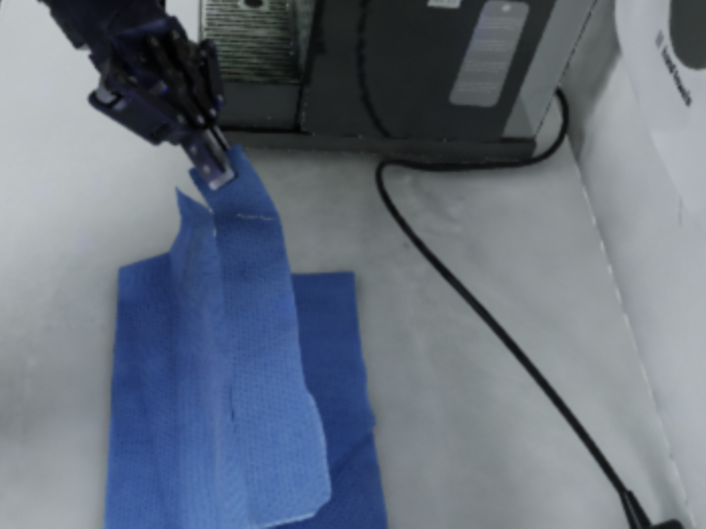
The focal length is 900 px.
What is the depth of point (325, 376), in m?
0.676
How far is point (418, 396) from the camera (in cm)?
67.4
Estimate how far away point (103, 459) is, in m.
0.619
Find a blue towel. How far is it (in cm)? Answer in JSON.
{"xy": [293, 431], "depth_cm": 51.2}
